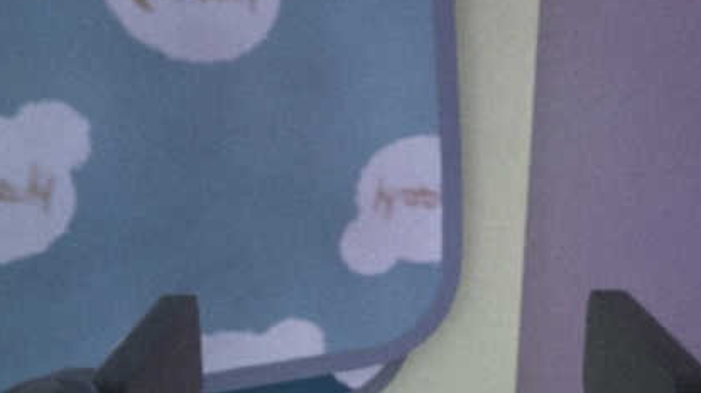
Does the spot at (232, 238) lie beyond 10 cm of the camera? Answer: Yes.
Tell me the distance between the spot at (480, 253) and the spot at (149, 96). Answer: 14.7 cm.
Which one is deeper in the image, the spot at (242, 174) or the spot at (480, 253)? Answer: The spot at (480, 253).
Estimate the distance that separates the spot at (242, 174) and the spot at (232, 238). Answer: 2.4 cm.
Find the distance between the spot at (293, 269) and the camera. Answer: 26.8 cm.
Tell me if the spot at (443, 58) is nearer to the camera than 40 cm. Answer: Yes.
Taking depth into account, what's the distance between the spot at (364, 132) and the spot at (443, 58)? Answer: 4.1 cm.
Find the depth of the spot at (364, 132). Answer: 26.4 cm.
